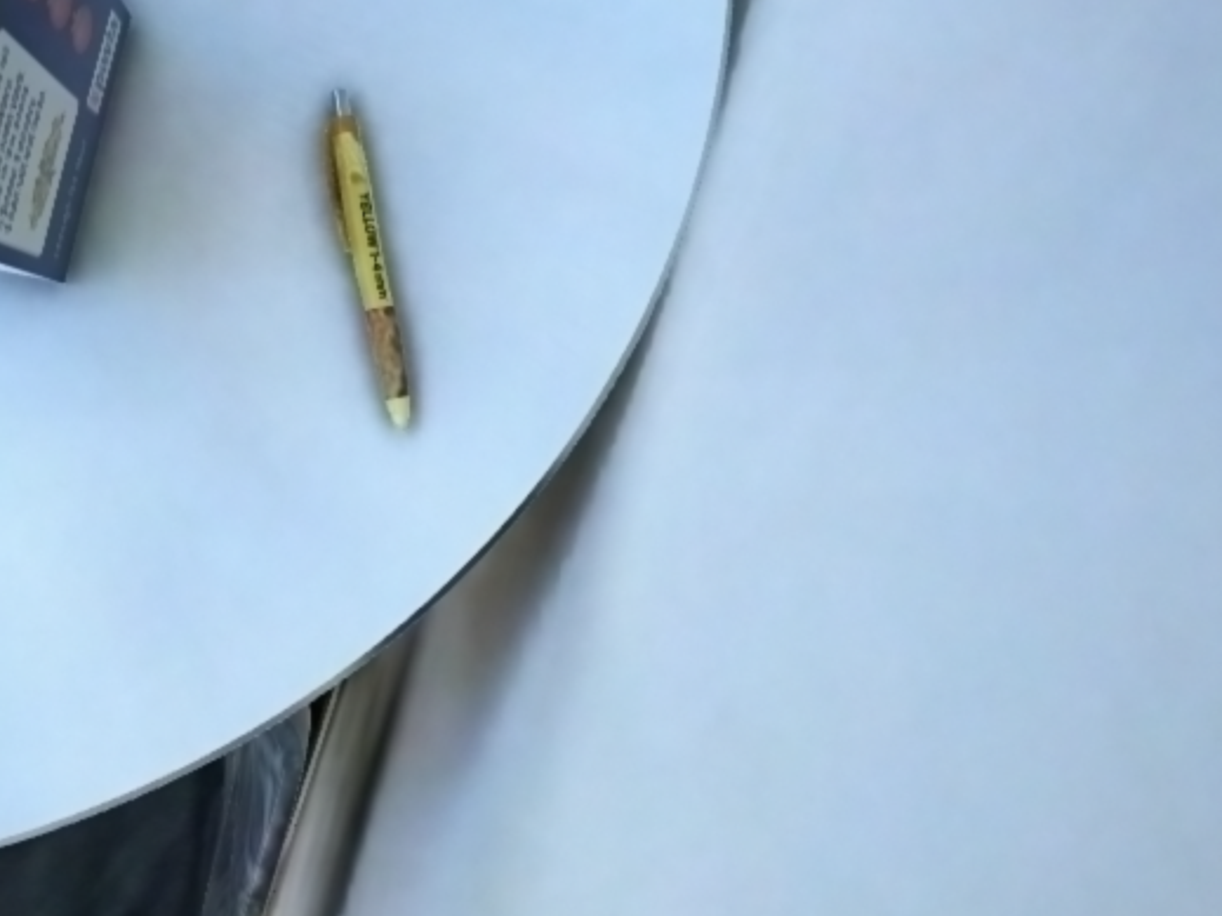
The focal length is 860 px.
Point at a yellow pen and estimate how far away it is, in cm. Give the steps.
Position in the image: (375, 295)
Endpoints: (330, 92), (398, 430)
Size in pixels = sqrt((398 - 330)^2 + (430 - 92)^2) = 345 px
Physical size ≈ 13.5 cm
Depth = focal length * physical size / size in pixels = 860 * 13.5 / 345 = 33.7 cm
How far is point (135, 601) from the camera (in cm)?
32.8
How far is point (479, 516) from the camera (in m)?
0.348
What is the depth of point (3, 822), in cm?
31.8
